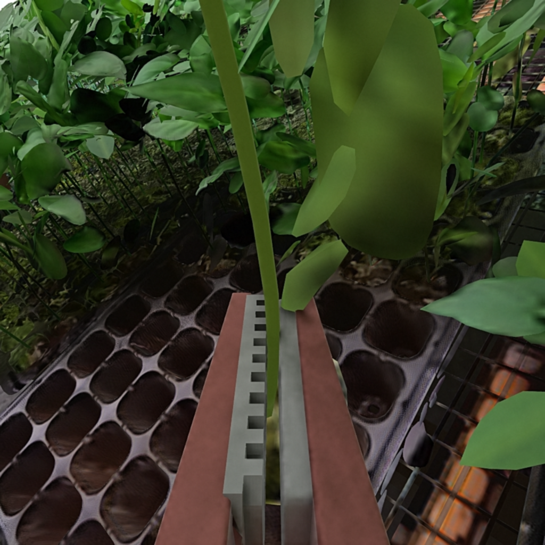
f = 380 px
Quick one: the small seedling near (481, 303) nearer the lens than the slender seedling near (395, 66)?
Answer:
nope
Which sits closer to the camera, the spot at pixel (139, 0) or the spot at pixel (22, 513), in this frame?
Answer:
spot at pixel (22, 513)
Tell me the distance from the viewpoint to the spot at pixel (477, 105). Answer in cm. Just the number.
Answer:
23.8
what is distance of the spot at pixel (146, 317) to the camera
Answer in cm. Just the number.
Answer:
32.6
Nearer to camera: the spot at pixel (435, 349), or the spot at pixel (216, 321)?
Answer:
spot at pixel (435, 349)
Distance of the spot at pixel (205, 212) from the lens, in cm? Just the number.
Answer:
37.6
